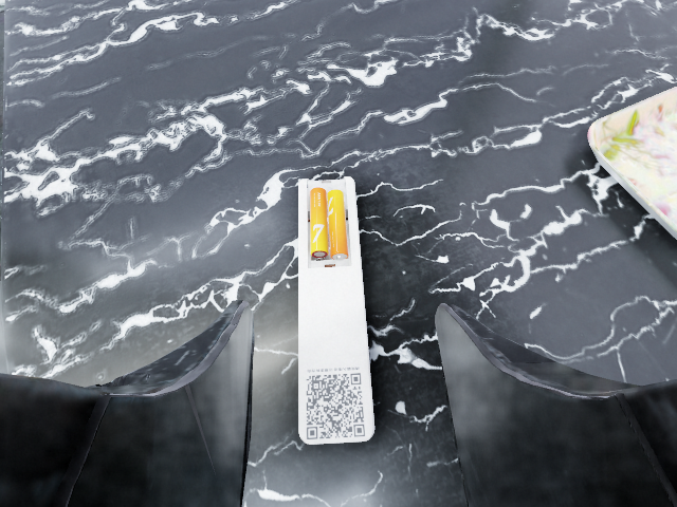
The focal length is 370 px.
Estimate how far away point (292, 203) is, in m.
0.248
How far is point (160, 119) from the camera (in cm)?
28.5
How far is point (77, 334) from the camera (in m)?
0.211
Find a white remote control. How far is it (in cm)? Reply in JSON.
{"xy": [340, 409], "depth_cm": 17.1}
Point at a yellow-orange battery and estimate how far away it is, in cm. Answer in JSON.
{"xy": [336, 226], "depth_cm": 20.9}
